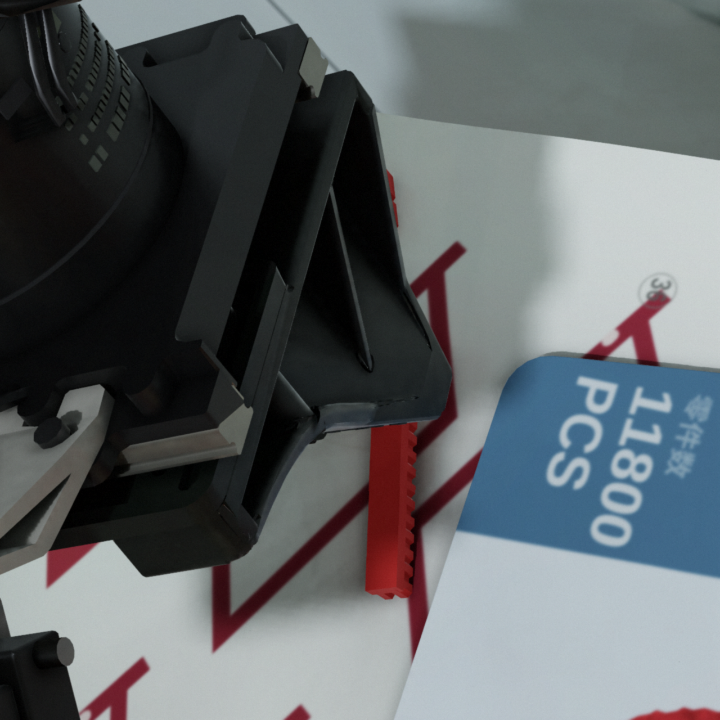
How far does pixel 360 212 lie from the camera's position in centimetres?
48.8

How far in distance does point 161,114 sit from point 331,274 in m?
0.054

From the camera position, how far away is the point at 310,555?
0.547 m

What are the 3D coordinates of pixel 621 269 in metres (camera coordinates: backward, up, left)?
(-0.544, 0.019, -0.053)

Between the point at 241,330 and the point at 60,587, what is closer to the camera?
the point at 241,330

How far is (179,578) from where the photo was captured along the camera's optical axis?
0.561m

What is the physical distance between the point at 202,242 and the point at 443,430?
144 mm

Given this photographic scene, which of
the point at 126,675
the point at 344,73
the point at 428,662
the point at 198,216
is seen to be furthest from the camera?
the point at 126,675

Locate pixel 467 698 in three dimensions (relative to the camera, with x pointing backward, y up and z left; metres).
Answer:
(-0.507, -0.065, -0.020)

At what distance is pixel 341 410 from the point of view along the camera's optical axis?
460mm

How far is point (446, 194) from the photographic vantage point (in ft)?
1.889

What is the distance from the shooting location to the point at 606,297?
54.2 cm

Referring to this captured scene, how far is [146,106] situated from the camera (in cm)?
42.3

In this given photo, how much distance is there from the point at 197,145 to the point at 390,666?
0.453 ft

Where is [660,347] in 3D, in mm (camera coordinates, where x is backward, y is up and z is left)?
(-530, 2, -60)

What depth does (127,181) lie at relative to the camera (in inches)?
16.25

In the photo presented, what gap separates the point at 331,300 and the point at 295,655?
0.094 meters

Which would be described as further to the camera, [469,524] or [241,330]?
[469,524]

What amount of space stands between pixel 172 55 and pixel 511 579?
12.5 centimetres

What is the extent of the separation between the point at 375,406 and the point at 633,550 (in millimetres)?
60

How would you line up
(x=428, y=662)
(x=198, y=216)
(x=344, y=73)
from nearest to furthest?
1. (x=198, y=216)
2. (x=344, y=73)
3. (x=428, y=662)

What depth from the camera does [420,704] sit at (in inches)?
20.10
